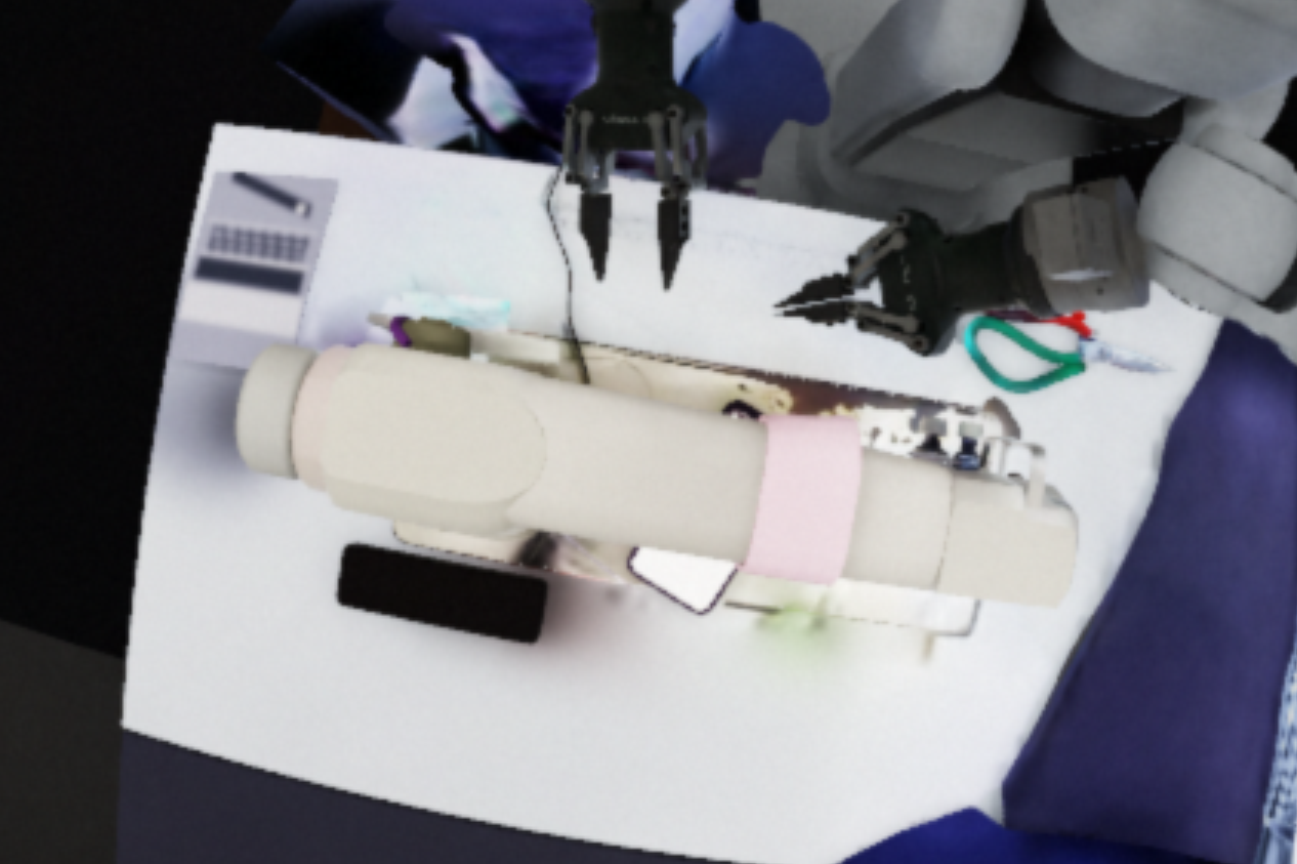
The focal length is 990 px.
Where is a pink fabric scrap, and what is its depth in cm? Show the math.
Location: (806, 533)
Opposite edges: (788, 580), (815, 415)
Apparent size = sqrt((815 - 788)**2 + (580 - 415)**2) = 167 px
Real size ~ 9.1 cm
Depth = focal length * real size / apparent size = 990 * 9.1 / 167 = 53.9 cm
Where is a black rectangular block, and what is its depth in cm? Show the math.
Location: (511, 598)
Opposite edges: (338, 573), (543, 612)
Apparent size = sqrt((543 - 338)**2 + (612 - 573)**2) = 209 px
Real size ~ 16.5 cm
Depth = focal length * real size / apparent size = 990 * 16.5 / 209 = 78.2 cm
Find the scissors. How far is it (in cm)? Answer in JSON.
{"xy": [1009, 315], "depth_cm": 75.2}
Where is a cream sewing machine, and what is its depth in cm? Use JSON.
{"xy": [969, 542], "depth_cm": 50.5}
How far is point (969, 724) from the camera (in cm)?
74.7
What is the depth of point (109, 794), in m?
1.535
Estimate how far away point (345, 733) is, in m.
0.775
